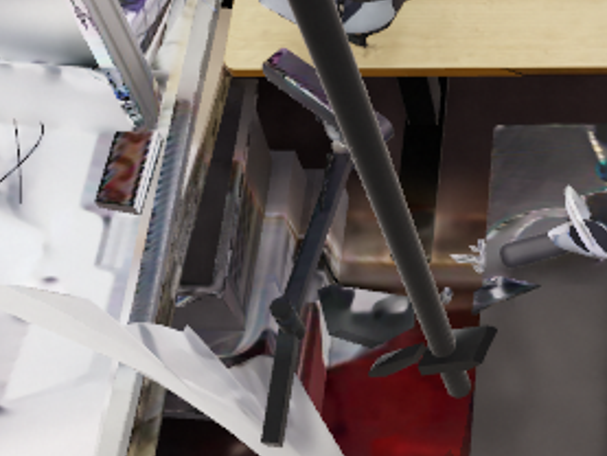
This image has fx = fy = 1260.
Please tell me the depth of point <211, 325> as seen from the camera. Answer in feet.
=> 7.2ft.
Please tell me the depth of point <456, 207> as seen from the camera. Answer in feet.
=> 8.1ft.
Please tell me the depth of point <215, 226> as seen from the camera. Answer in feet.
=> 7.5ft.
Please tell me the depth of point <489, 286> as seen from the camera. Answer in feet.
=> 5.0ft.
Please tell me the depth of point <353, 417> as seen from the camera. Answer in feet.
=> 7.7ft.
